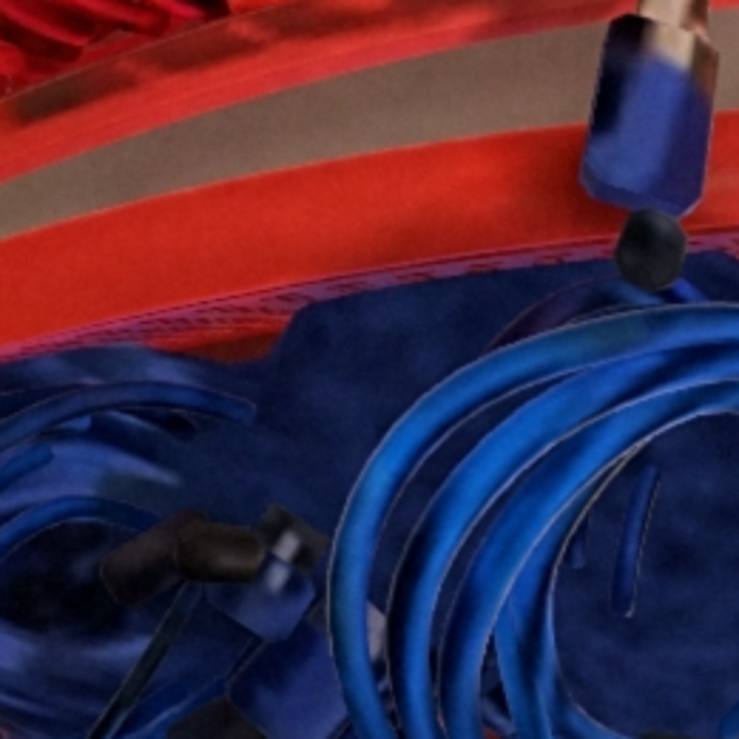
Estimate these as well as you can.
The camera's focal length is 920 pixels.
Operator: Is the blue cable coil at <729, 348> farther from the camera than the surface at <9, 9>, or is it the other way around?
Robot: The surface at <9, 9> sits farther back.
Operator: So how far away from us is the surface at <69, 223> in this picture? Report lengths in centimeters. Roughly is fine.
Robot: 9 cm.
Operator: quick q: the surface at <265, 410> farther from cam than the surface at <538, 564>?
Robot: yes
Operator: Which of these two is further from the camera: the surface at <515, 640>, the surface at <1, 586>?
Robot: The surface at <1, 586> is deeper.
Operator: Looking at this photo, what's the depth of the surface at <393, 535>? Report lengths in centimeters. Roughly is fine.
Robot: I'd estimate 12 cm.
